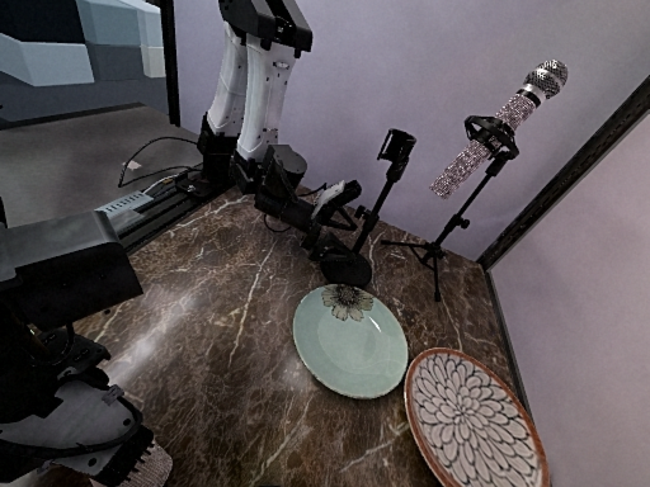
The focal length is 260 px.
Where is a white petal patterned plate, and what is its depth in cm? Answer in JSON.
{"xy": [442, 420], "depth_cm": 38.6}
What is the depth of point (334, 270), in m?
0.53
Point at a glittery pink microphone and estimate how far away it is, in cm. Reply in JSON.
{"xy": [545, 86], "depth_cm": 37.1}
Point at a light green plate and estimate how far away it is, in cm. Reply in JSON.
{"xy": [351, 322], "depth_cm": 46.6}
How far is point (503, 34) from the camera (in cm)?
51.0
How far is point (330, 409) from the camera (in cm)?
35.9
